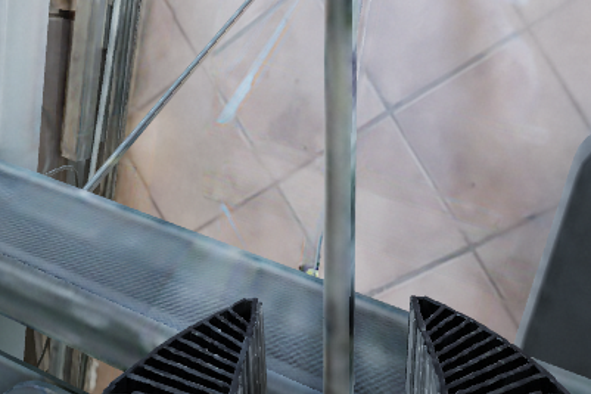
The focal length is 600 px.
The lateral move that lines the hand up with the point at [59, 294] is 9.2 cm to the left.
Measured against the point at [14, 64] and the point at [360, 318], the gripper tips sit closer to the point at [360, 318].
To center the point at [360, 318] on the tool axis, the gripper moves 0.9 cm to the right and 1.9 cm down.
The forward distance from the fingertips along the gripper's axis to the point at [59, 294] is 4.4 cm.
